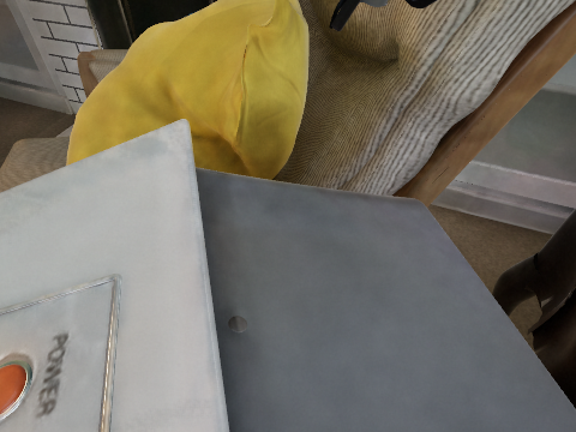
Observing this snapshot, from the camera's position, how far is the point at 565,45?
0.277 metres

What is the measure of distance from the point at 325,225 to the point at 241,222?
39mm

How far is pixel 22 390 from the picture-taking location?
0.274ft

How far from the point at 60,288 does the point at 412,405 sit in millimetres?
112

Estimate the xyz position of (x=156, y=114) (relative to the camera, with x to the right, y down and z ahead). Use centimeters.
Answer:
(-12.9, -9.9, 34.4)

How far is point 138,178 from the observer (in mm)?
132

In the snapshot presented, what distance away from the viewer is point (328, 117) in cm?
44.3

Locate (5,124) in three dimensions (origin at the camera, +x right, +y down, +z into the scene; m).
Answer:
(-1.334, -0.432, 1.619)

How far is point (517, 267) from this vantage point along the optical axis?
0.733 metres

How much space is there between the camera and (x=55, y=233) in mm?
120

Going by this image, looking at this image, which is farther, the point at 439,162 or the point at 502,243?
the point at 502,243

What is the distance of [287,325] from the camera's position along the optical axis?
116 millimetres

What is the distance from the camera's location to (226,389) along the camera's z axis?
95 mm

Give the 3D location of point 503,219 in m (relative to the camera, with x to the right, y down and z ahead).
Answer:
(0.724, 0.011, 1.272)

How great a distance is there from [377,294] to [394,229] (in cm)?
4.4

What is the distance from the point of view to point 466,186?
125.5 centimetres

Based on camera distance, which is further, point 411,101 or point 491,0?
point 411,101

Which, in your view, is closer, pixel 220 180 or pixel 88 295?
pixel 88 295

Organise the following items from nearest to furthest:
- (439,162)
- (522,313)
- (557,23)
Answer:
(557,23) < (439,162) < (522,313)

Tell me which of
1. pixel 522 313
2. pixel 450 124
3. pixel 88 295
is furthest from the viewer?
pixel 522 313

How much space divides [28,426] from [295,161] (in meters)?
0.440

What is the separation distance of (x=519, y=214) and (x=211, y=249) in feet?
4.464

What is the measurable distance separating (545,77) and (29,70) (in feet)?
6.572
